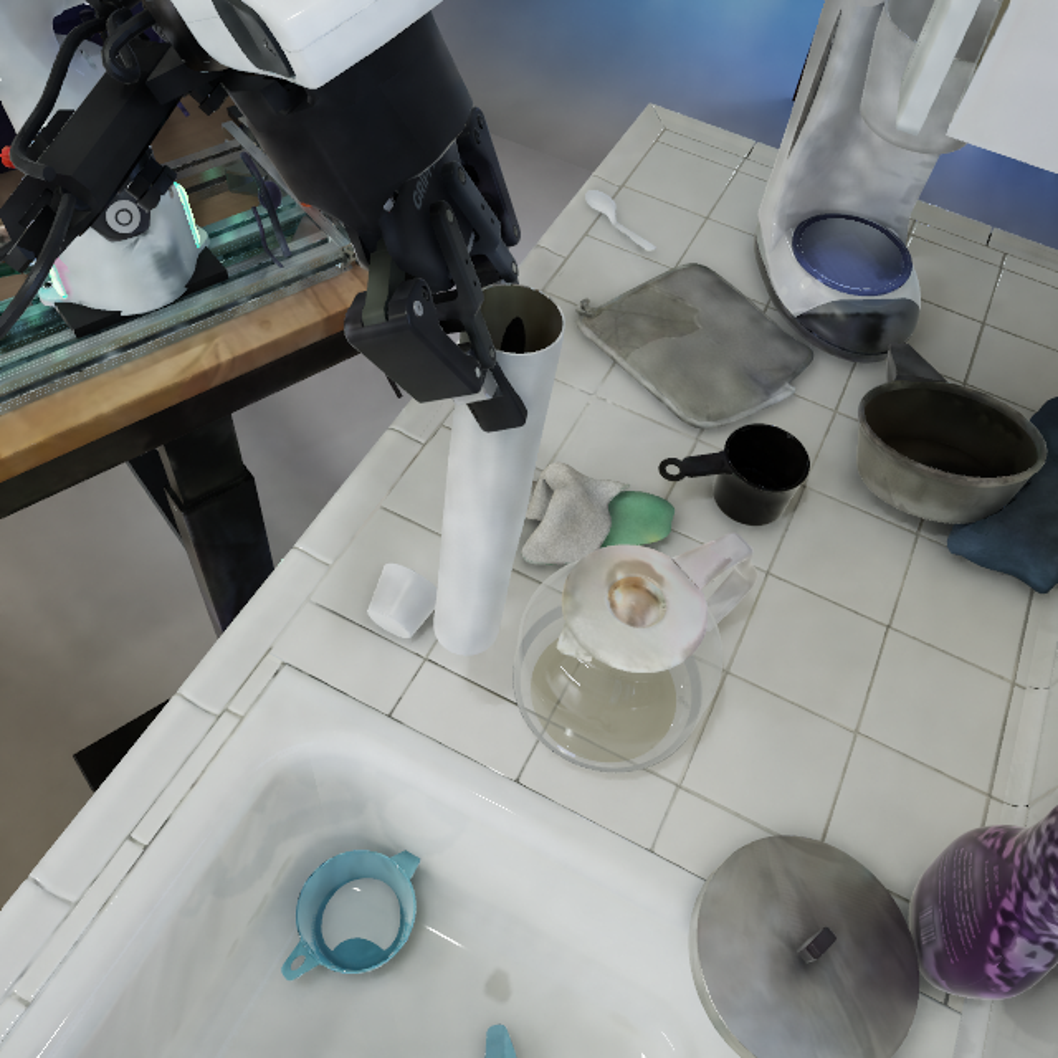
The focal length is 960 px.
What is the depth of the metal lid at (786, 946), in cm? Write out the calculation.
Physical span ≈ 15.8 cm
Edges: (687, 946), (914, 946)
Apparent span = 914 - 687 = 227 px
Depth = focal length · physical span / apparent span = 960 · 15.8 / 227 = 66.8 cm
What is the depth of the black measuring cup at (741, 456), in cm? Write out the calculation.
Physical span ≈ 8.2 cm
Edges: (715, 500), (762, 423)
Apparent span = √((762 - 715)² + (500 - 423)²) = 90 px
Depth = focal length · physical span / apparent span = 960 · 8.2 / 90 = 87.5 cm
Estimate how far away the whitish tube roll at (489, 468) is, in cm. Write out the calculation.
Physical span ≈ 4.3 cm
Edges: (448, 460), (532, 478)
Apparent span = √((532 - 448)² + (478 - 460)²) = 86 px
Depth = focal length · physical span / apparent span = 960 · 4.3 / 86 = 48.0 cm
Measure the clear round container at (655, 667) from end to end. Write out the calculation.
Physical span ≈ 16.9 cm
Edges: (578, 766), (656, 550)
Apparent span = √((656 - 578)² + (766 - 550)²) = 230 px
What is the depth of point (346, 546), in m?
0.832
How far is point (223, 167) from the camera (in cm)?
115.2
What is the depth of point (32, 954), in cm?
62.9
